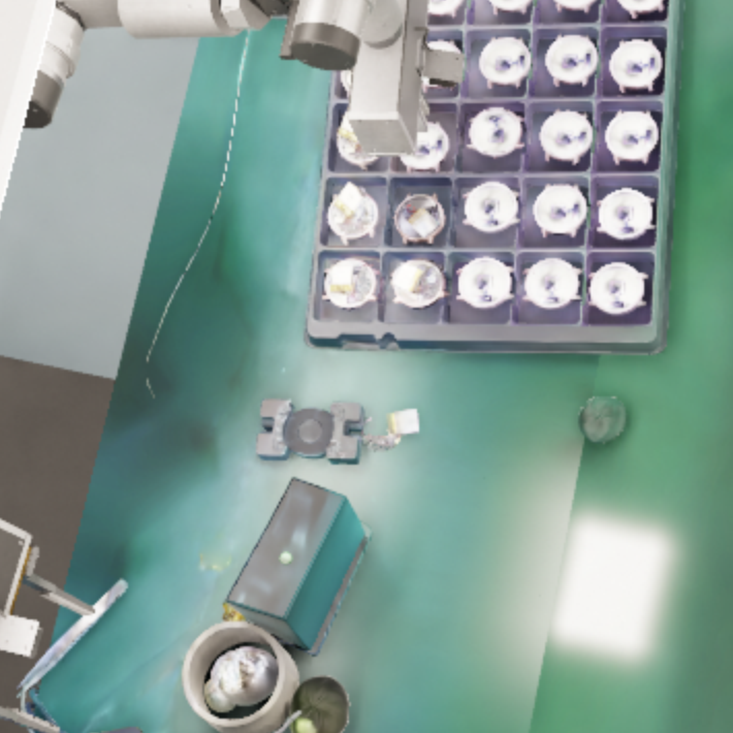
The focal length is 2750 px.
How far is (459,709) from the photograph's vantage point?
7.411ft

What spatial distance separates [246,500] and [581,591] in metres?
0.297

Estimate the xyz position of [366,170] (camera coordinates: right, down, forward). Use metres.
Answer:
(0.000, -0.173, 2.418)

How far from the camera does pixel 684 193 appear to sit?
93.03 inches

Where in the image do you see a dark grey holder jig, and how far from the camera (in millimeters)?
[312,440], 2347 millimeters

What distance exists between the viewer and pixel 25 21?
1.886m

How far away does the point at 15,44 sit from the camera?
188.1 cm

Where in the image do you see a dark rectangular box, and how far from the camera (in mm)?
[281, 570], 2215 mm

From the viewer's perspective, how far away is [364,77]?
2.227m

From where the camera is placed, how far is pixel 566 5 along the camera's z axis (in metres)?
2.426

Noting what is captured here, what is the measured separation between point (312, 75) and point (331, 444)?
0.355m

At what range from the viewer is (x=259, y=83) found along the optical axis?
247.6 cm

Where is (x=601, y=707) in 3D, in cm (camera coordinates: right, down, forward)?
(18.9, 27.3, 223.7)

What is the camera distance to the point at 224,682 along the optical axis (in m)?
2.259

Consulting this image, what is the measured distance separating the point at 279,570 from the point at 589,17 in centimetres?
58.3

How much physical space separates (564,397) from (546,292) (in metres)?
0.094
